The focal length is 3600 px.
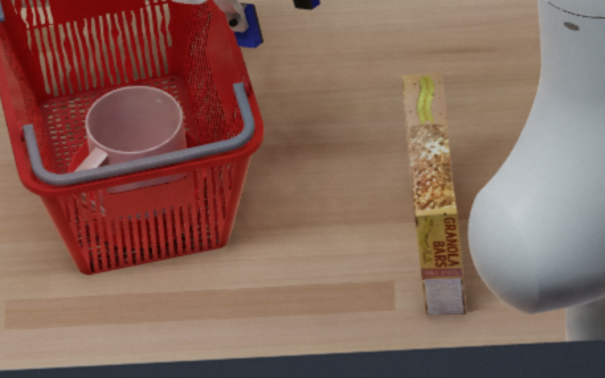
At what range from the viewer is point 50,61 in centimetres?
319.0

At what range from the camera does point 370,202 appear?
3.042 meters

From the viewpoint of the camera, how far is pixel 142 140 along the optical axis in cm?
304.6

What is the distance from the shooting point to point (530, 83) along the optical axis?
10.265 ft

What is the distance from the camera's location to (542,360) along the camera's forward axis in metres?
2.066

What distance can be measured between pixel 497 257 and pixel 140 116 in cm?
63.0

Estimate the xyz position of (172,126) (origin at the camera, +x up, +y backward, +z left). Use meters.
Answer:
(0.053, -3.017, 0.109)

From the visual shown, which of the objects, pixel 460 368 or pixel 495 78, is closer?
pixel 460 368

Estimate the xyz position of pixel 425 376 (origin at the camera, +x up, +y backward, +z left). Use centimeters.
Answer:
(-10.7, -206.4, -7.1)

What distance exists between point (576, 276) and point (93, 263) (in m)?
0.657

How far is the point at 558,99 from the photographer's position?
243.2 centimetres

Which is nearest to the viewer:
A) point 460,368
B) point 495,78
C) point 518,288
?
point 460,368

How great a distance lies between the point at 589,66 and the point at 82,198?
2.237 feet

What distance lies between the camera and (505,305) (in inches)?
116.15

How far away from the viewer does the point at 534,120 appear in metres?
2.465

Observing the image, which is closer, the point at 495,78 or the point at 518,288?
the point at 518,288

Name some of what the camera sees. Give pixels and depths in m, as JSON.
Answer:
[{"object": "red basket", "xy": [31, 94], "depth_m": 3.122}]

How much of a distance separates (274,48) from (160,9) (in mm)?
119
